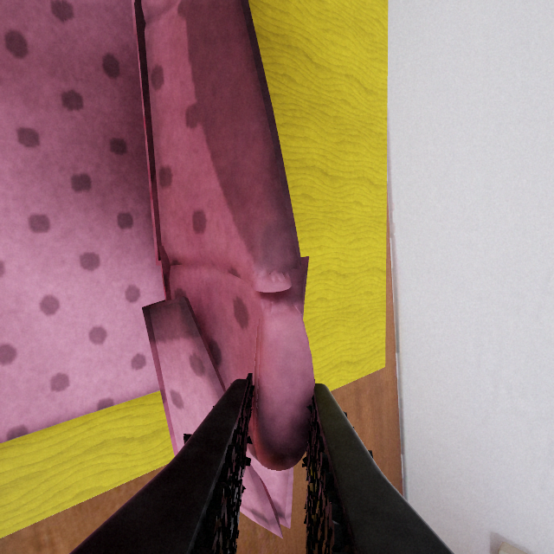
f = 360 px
Estimate the distance between the camera and the spot at pixel <50, 377>. Use cm. Number only. Answer: 16.4
Camera-to-spot at pixel <71, 125> range, in cm? Number only. Answer: 16.3
In the actual world, the spot at pixel <183, 173> is how far from the spot at pixel <275, 30>, in cm? Number only. Answer: 17.3
How far away from the viewer does the spot at pixel <242, 454> sit, in cm? Number only. Answer: 8.2
